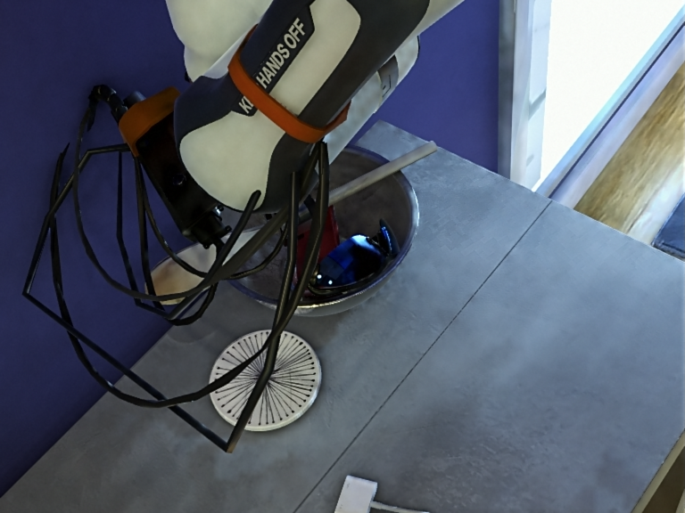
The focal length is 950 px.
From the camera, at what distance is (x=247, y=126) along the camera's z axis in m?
0.531

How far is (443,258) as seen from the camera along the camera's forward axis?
0.940 m

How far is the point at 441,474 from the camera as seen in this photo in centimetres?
80.3

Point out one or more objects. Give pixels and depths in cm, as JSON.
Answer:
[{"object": "wooden spoon", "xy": [359, 183], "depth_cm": 89.8}]

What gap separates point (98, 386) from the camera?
3.046ft

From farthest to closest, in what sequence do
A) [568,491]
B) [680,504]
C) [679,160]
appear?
[679,160] > [680,504] > [568,491]

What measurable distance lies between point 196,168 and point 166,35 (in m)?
0.261

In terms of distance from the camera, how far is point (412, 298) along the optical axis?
915 millimetres

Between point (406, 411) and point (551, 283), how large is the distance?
191mm

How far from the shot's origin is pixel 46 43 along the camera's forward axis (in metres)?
0.699

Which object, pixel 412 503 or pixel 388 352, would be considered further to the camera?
pixel 388 352

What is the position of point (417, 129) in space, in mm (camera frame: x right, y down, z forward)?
(99, -166, 1249)

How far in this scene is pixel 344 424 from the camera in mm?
843

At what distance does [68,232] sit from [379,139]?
383 mm

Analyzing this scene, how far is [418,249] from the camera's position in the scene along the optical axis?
0.950 metres

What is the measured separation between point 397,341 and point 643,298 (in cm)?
23.1

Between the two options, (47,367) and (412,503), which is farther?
(47,367)

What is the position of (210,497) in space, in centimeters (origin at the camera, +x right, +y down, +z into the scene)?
(-11.3, 20.7, 81.7)
